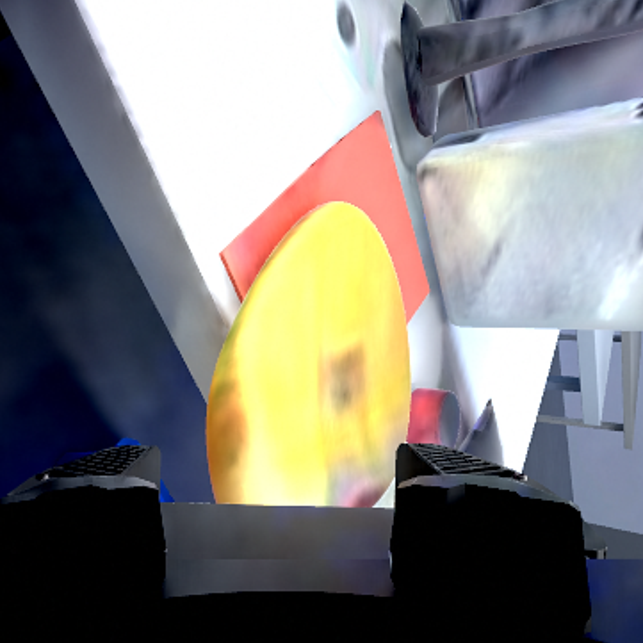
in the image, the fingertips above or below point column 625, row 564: above
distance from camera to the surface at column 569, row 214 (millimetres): 359
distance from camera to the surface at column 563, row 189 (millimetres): 351
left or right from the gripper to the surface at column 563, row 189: right
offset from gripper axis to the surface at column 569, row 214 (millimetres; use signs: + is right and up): (202, 120)
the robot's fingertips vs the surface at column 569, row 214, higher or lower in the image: lower
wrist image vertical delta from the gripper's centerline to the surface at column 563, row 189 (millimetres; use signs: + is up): 136
